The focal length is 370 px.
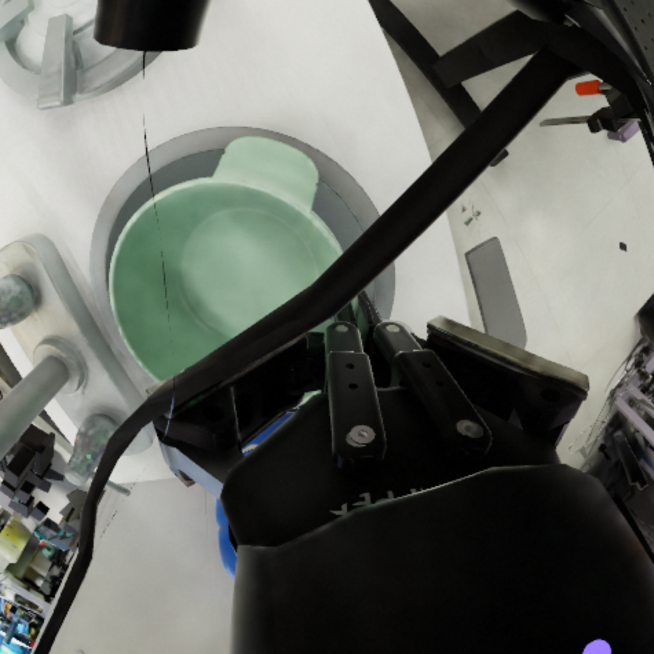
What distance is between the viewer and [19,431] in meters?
0.127

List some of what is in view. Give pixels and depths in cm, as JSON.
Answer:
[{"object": "tap knob", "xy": [7, 307], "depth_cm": 13.4}, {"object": "spray bottle", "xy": [3, 547], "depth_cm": 60.5}]

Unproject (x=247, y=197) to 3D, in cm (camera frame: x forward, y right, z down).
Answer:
(17.0, -3.9, -6.4)

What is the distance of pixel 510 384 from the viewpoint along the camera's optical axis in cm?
10.8

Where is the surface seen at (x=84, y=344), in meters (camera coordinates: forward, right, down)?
(0.174, -0.135, 0.014)

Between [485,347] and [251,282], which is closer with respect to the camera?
[485,347]

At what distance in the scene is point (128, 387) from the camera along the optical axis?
19.9 centimetres

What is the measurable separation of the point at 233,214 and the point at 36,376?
0.461ft

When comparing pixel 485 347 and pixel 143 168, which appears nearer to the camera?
pixel 485 347

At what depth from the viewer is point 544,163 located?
0.987 meters

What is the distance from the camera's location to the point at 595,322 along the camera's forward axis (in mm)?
1300

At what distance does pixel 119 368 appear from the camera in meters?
0.195

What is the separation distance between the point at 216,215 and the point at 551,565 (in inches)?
7.56

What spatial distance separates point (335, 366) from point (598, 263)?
5.077 ft

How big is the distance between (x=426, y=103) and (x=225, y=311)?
988 mm

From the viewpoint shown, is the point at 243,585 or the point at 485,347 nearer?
the point at 243,585

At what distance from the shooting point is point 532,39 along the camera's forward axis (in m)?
0.400

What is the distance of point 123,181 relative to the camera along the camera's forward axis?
0.486 ft
